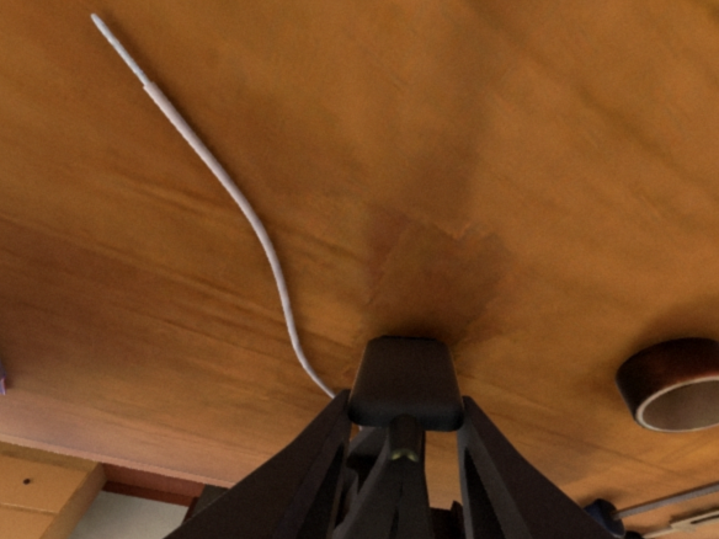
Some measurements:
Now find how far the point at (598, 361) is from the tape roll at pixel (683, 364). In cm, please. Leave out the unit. 2.8
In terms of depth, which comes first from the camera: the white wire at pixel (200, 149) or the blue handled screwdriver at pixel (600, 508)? white wire
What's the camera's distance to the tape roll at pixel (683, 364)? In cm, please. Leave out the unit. 10.2
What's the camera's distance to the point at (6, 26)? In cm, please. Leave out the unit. 9.0
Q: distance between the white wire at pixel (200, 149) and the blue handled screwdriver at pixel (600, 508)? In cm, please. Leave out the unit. 30.7
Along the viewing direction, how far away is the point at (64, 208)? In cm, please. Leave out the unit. 12.0
